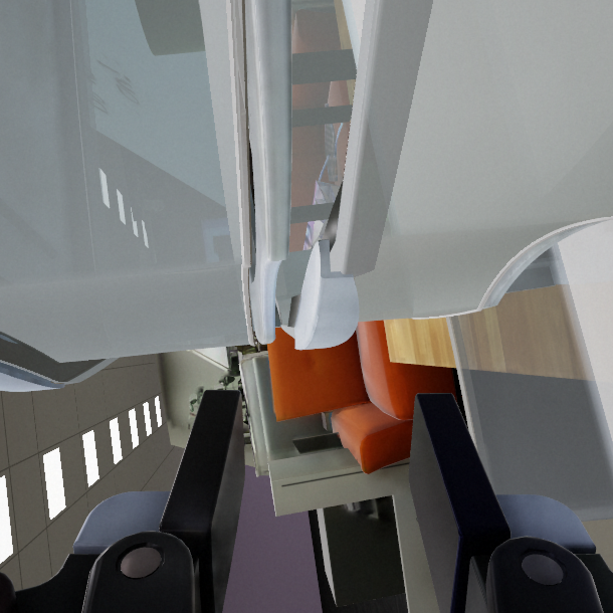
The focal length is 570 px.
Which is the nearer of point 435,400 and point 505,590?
point 505,590

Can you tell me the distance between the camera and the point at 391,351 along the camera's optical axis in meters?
0.926

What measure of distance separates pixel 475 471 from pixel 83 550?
0.058 m

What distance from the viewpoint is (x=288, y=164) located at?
0.079 metres

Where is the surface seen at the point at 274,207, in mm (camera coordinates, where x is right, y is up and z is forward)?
(-5, 15, 88)

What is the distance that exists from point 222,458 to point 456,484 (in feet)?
0.118

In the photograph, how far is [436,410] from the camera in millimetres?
104

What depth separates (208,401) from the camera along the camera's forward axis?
105 mm

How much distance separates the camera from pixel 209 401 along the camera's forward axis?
0.105 m

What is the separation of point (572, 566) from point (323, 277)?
2.44 inches

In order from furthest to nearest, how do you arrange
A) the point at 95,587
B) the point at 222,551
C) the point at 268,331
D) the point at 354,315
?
the point at 268,331 > the point at 354,315 > the point at 222,551 > the point at 95,587

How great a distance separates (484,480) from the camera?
8.6 cm

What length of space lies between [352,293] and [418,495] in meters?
0.041

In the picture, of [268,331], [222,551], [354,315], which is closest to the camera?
[222,551]

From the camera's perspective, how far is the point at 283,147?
2.95 inches

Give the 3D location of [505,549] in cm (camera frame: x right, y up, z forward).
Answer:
(2.5, -3.0, 7.1)

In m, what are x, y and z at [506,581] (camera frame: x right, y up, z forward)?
(0.023, -0.032, 0.066)

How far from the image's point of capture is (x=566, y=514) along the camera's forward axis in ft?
0.272

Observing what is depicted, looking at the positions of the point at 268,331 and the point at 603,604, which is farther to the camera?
the point at 268,331

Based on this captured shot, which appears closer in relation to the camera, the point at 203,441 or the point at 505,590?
the point at 505,590

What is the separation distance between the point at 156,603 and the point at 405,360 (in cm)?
80.5

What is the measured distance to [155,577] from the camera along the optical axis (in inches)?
2.62
